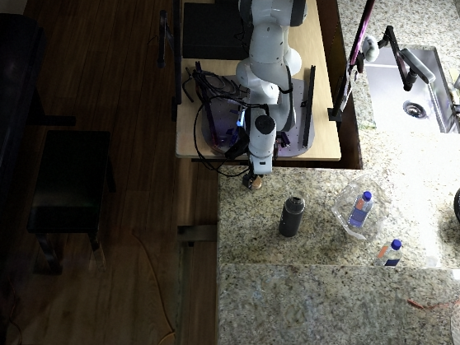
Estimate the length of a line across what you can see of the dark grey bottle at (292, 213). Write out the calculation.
Physical span ≈ 6.9 cm
Edges: (282, 210), (302, 216)
Apparent span = √((302 - 282)² + (216 - 210)²) = 21 px
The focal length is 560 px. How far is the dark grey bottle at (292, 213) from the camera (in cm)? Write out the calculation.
Distance from the camera = focal length × physical span / apparent span = 560 × 6.9 / 21 = 184.0 cm
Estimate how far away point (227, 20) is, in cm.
266.3
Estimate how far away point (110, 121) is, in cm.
344.1
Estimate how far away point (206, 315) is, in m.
2.76
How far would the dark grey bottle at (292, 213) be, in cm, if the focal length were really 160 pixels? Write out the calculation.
Distance from the camera = focal length × physical span / apparent span = 160 × 6.9 / 21 = 52.6 cm
